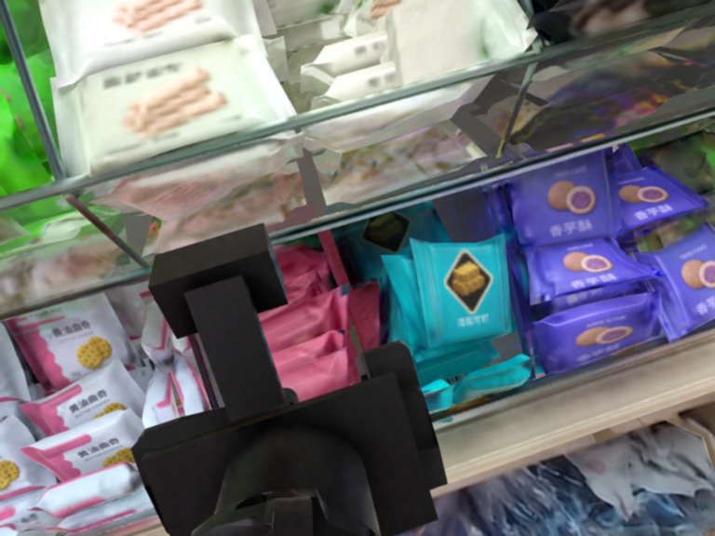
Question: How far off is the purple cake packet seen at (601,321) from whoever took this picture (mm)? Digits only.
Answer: 315

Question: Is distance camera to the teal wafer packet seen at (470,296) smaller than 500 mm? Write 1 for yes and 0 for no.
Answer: 1

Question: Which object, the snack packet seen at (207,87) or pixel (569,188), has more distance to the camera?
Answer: pixel (569,188)

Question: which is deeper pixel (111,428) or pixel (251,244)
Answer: pixel (111,428)

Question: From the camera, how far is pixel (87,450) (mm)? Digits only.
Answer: 319

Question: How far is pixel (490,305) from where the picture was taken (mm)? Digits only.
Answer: 305

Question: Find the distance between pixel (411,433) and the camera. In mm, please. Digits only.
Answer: 201

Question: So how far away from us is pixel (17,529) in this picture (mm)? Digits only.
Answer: 296

